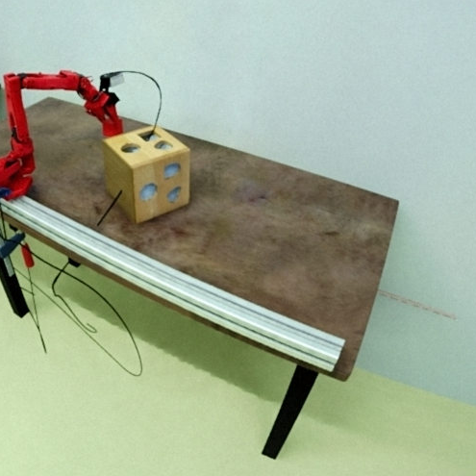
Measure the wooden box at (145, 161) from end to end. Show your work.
Physical size ≈ 19.3 cm
Endpoints: (136, 129), (160, 214)
Size in the image = √((160 - 136)² + (214 - 129)²) = 88 px
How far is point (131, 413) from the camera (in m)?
1.22
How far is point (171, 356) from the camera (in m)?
1.42
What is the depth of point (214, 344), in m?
1.47
